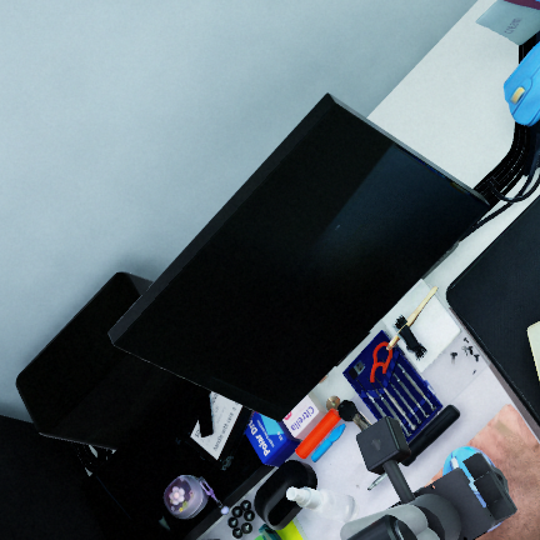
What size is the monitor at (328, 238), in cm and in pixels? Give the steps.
Actual size ≈ 33.3 cm
Edges: (196, 384), (411, 148)
Size in pixels = √((411 − 196)² + (384 − 148)²) = 319 px
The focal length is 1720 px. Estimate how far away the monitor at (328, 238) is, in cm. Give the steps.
Depth = focal length × actual size ÷ size in pixels = 1720 × 33.3 ÷ 319 = 179.5 cm
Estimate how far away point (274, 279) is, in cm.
173.0
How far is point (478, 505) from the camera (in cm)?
161.8
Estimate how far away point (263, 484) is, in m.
1.924
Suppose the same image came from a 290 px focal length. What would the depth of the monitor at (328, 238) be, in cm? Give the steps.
Depth = focal length × actual size ÷ size in pixels = 290 × 33.3 ÷ 319 = 30.3 cm
